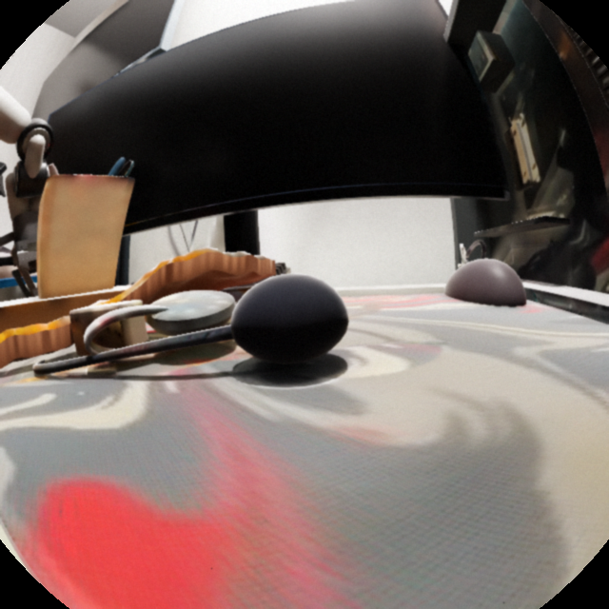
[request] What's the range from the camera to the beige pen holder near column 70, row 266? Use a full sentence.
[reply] The distance between the lens and the beige pen holder near column 70, row 266 is 164 millimetres.
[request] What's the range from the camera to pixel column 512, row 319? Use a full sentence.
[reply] The distance between the lens and pixel column 512, row 319 is 125 millimetres.
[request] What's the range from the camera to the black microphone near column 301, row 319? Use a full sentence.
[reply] The distance between the lens and the black microphone near column 301, row 319 is 76 millimetres.
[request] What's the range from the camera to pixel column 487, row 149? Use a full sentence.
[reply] The distance between the lens and pixel column 487, row 149 is 216 millimetres.
